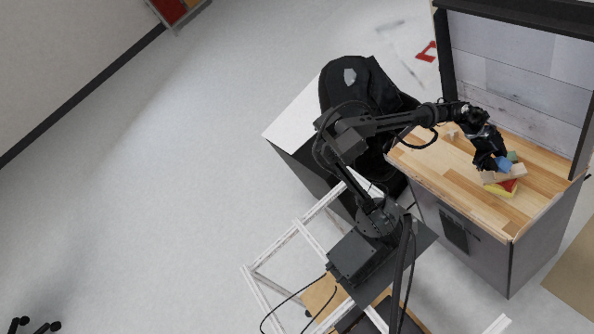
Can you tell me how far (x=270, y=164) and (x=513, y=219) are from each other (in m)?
1.402

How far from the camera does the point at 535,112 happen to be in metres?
0.749

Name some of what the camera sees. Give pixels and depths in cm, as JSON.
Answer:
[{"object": "wooden rectangular block", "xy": [518, 167], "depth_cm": 73.8}, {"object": "yellow block", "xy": [502, 192], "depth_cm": 77.9}, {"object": "dark rectangular panel", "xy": [455, 224], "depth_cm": 94.7}]

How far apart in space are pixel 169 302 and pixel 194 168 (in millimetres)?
896

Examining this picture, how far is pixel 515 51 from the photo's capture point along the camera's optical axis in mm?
674

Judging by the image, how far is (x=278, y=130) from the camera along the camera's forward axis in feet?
4.458

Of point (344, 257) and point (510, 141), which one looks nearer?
point (344, 257)

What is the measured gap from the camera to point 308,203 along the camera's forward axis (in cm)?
170.8

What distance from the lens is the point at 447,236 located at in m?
1.099

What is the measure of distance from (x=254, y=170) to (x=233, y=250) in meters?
0.502

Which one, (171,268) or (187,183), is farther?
(187,183)

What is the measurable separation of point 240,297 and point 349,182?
3.821ft

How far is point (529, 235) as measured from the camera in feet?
2.588

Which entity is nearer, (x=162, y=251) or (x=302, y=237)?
(x=302, y=237)

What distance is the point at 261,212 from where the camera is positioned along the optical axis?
1.814m

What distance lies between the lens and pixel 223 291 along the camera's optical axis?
5.387 ft

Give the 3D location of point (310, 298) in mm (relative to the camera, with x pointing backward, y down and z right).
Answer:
(-1247, 491, 50)

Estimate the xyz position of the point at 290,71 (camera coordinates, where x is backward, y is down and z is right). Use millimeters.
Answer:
(-2433, -694, -44)
